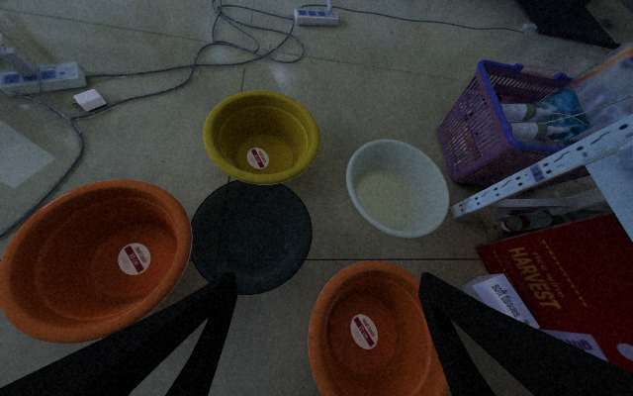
Input: How far does the orange basin near column 103, row 274 lie from the point of view of this shot? Roughly is fine.
Output: about 50 centimeters
Input: How far is the white basin near column 407, row 193 from me, looking through this camera? Roughly is fine.
Output: about 73 centimeters
Input: Depth check: which is nearer the camera, the surface at column 551, row 144 or the white metal shelf rack near column 590, row 148?
Output: the white metal shelf rack near column 590, row 148
Input: The dark grey basin near column 248, row 233 is how far from the camera? Roughly is fine.
Output: about 59 centimeters
Input: Estimate depth: the surface at column 114, row 294. Roughly is fine.
Output: about 49 centimeters
